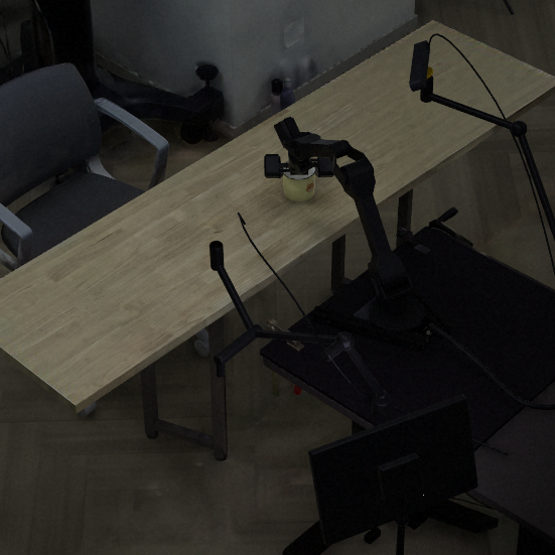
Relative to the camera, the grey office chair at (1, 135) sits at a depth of 15.8 feet.
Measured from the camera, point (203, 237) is 14.8 feet away.
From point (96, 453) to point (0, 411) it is 1.2 feet.
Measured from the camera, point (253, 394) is 16.5 feet away.
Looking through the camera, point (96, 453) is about 15.9 feet away.
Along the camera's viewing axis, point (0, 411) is 16.4 feet out.
